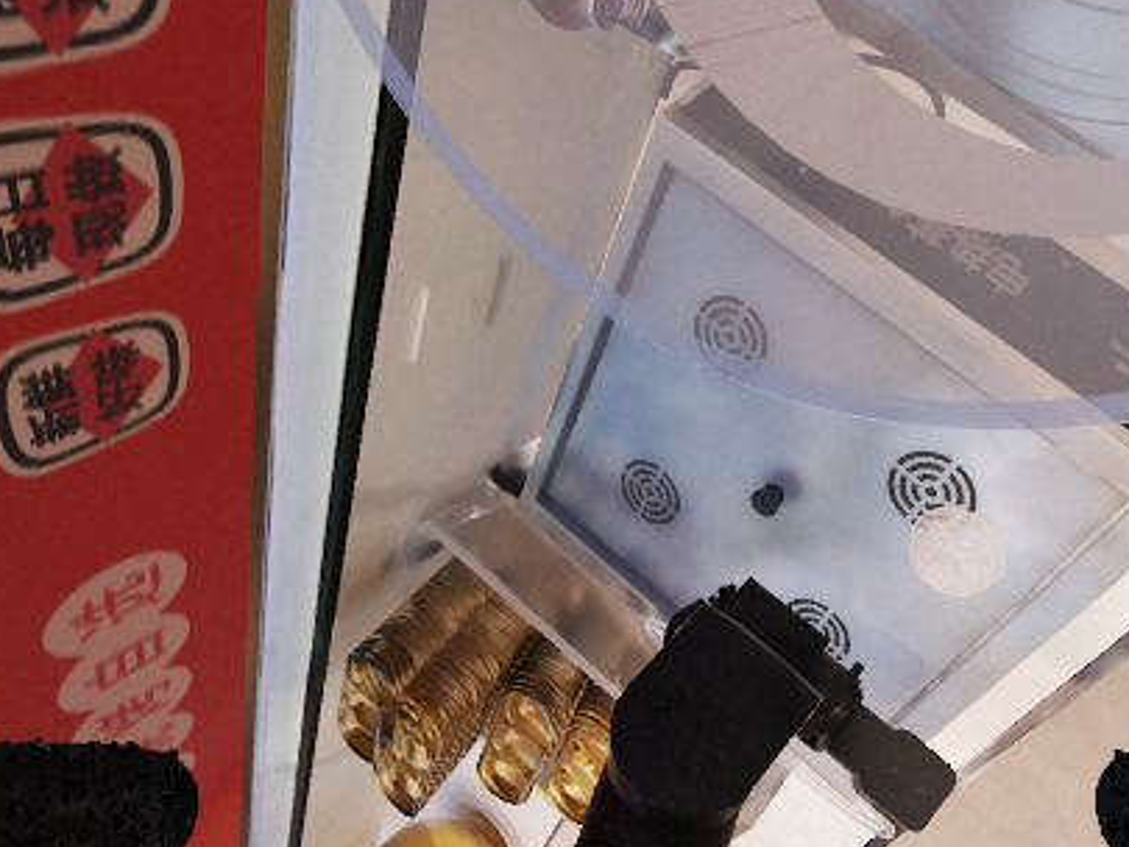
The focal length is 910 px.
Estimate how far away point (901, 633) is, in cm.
80.0
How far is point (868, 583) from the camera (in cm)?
79.7
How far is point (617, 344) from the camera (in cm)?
84.4
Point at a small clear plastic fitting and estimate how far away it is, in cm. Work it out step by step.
Location: (965, 569)
Opposite edges: (920, 515), (989, 584)
Size in the image = √((989 - 920)² + (584 - 515)²) = 98 px
Real size ≈ 7.3 cm
Depth = focal length × real size / size in the image = 910 × 7.3 / 98 = 67.8 cm
